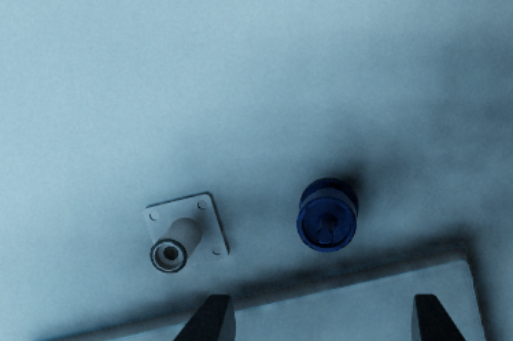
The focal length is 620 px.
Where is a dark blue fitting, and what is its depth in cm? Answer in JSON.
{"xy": [321, 214], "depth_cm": 14.0}
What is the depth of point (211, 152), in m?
0.151
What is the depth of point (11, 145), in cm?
15.1
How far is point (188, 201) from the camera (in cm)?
15.2
